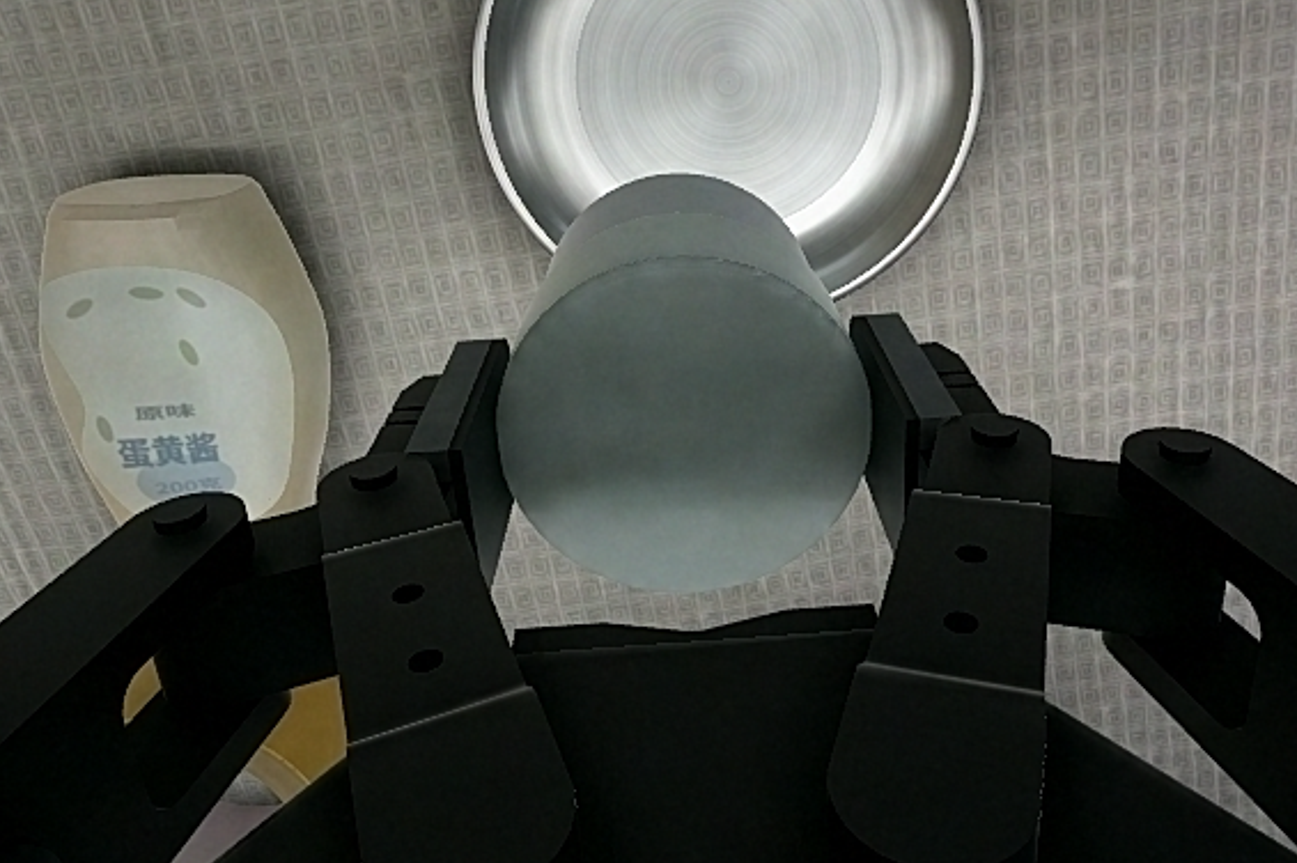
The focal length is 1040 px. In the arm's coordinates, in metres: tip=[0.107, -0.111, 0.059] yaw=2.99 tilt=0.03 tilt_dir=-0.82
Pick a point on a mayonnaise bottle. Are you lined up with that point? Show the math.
Mayonnaise bottle: at (221, 324)
Going straight down, the gripper lands at: (684, 313)
Offset right in the image ≈ -0.123 m
Offset up in the image ≈ -0.025 m
Image right, in the arm's axes = (cos(yaw), sin(yaw)) = (cos(2.99), sin(2.99)) = (-0.989, 0.151)
Image up, in the arm's axes = (-sin(yaw), cos(yaw)) = (-0.151, -0.989)
Move = offset right × image right + offset up × image up = -0.123 × (-0.989, 0.151) + (-0.025) × (-0.151, -0.989) = (0.125, 0.006) m
New position = tip + move = (0.107, -0.111) + (0.125, 0.006) = (0.232, -0.105) m
Distance to move = √(0.125² + 0.006²) = 0.125 m
Lined up (within 0.02 m)? 0.125 ≥ 0.02, so no
